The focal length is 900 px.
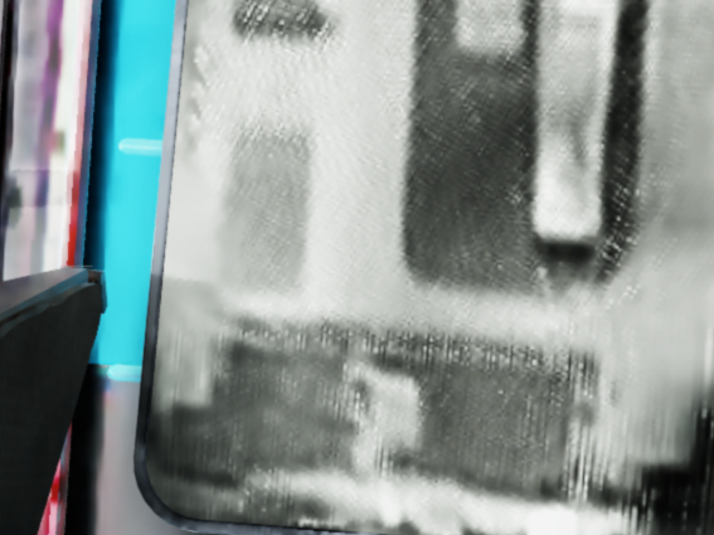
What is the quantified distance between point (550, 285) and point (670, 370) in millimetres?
18

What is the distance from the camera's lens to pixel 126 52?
12.5cm

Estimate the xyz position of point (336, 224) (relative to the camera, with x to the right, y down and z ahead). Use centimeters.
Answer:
(-0.2, -0.5, 11.0)

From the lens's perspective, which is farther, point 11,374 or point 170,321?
point 170,321

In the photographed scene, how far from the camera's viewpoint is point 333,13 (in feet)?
0.37

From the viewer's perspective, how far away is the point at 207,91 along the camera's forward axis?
111 millimetres

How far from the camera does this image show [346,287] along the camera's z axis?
0.11 metres

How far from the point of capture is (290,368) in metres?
0.11

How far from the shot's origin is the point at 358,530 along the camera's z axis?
108 mm

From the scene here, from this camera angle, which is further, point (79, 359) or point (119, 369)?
point (119, 369)

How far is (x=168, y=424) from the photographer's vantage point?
10.9 cm

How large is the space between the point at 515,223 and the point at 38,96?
0.213 ft

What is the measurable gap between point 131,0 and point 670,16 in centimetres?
7.2

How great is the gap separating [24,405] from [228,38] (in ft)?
0.17

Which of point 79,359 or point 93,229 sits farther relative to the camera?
point 93,229

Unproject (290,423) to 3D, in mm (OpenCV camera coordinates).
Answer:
(-8, 19, 109)

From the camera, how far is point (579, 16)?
0.365 ft

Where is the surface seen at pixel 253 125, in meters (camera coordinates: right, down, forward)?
(-0.013, -0.018, 0.111)

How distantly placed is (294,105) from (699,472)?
0.07 meters

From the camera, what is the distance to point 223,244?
0.11 meters
